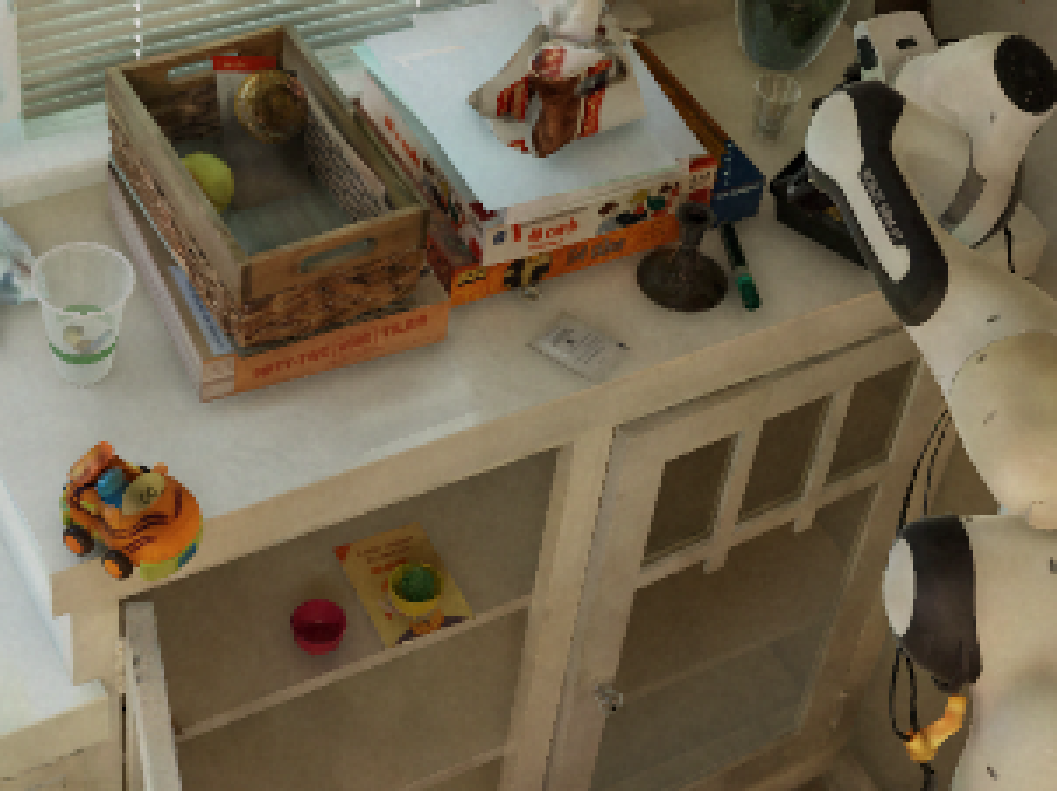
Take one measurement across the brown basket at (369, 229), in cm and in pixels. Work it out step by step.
Actual span ≈ 21.8 cm
Edge pixels: (168, 245), (363, 118)
Span in the image = √((363 − 168)² + (245 − 118)²) = 233 px
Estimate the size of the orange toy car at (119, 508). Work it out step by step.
Actual span ≈ 12.5 cm
Edge pixels: (70, 478), (195, 555)
Span in the image = √((195 − 70)² + (555 − 478)²) = 147 px
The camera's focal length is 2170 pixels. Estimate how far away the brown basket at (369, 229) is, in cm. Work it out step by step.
Distance from the camera = focal length × actual span ÷ span in the image = 2170 × 21.8 ÷ 233 = 203.0 cm
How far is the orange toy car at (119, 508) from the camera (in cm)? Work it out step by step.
Distance from the camera = focal length × actual span ÷ span in the image = 2170 × 12.5 ÷ 147 = 184.5 cm
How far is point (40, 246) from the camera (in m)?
2.127
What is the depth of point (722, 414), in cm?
225.9
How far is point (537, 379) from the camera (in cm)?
208.2
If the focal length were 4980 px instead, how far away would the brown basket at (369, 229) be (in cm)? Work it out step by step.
Distance from the camera = focal length × actual span ÷ span in the image = 4980 × 21.8 ÷ 233 = 465.9 cm
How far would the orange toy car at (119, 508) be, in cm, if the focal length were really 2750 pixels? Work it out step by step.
Distance from the camera = focal length × actual span ÷ span in the image = 2750 × 12.5 ÷ 147 = 233.8 cm
